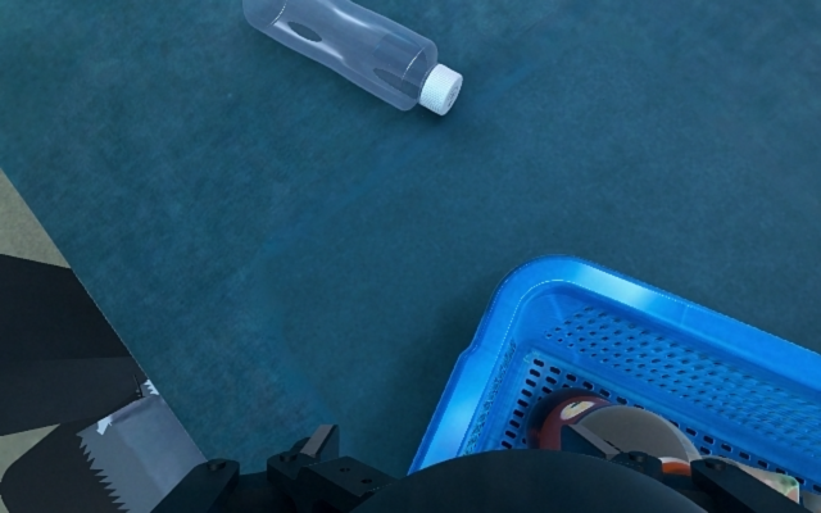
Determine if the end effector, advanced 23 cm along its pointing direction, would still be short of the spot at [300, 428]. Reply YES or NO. NO
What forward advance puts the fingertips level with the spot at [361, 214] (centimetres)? 15.5 cm
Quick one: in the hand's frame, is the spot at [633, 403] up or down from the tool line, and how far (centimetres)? 1.1 cm down
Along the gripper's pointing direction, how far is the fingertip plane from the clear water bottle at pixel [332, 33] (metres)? 0.119 m
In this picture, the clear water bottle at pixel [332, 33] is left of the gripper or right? Left
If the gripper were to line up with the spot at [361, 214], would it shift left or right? Left
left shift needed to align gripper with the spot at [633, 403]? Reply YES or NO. NO
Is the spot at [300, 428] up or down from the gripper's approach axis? Down
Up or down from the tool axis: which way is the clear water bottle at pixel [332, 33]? Up
